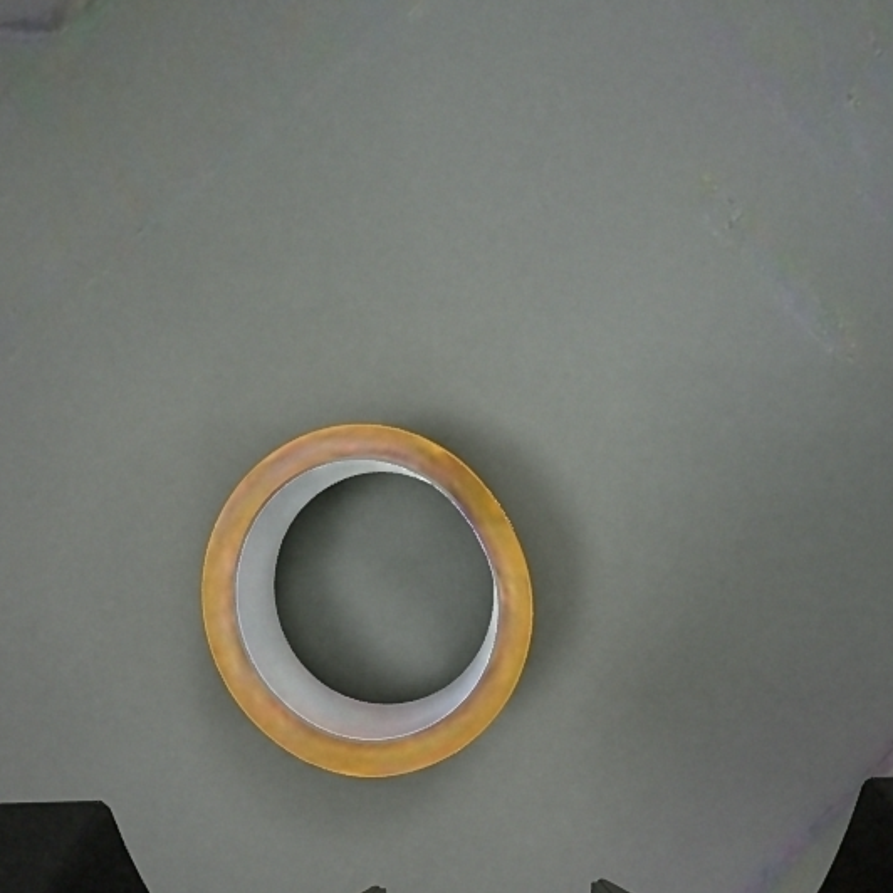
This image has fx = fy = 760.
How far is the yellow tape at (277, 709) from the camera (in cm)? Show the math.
Real size ≈ 9.7 cm
Opposite edges: (287, 443), (445, 758)
Apparent size = √((445 - 287)² + (758 - 443)²) = 352 px
Distance from the camera = focal length × real size / apparent size = 760 × 9.7 / 352 = 20.9 cm
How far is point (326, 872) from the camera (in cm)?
24.5
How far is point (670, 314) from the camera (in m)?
0.261
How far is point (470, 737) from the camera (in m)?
0.208
